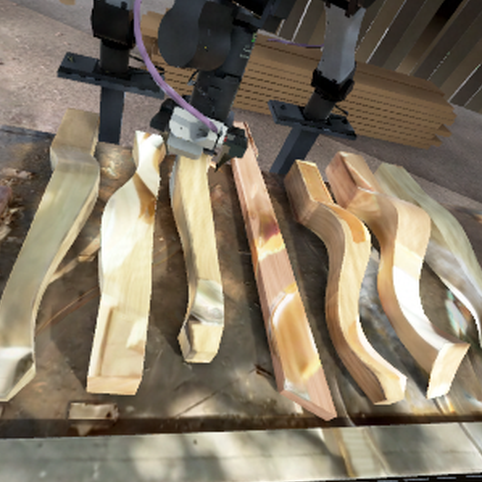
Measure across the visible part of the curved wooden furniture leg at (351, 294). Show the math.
Physical span ≈ 38.9 cm
Edge pixels: (312, 162), (385, 404)
Span in the image = √((385 − 312)² + (404 − 162)²) = 253 px
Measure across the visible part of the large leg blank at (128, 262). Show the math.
Physical span ≈ 5.7 cm
Edge pixels: (98, 260), (151, 265)
Span in the image = √((151 − 98)² + (265 − 260)²) = 53 px
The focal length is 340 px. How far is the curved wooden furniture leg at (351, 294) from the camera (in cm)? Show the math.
Distance from the camera = focal length × physical span / span in the image = 340 × 38.9 / 253 = 52.3 cm
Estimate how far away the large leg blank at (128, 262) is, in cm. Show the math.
Distance from the camera = focal length × physical span / span in the image = 340 × 5.7 / 53 = 36.6 cm
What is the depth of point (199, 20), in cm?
32.8
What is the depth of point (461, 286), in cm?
55.4
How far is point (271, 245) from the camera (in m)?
0.506
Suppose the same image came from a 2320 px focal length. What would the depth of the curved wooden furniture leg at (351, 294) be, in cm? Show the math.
Distance from the camera = focal length × physical span / span in the image = 2320 × 38.9 / 253 = 356.7 cm
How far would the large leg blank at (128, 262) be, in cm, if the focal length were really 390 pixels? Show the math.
Distance from the camera = focal length × physical span / span in the image = 390 × 5.7 / 53 = 41.9 cm
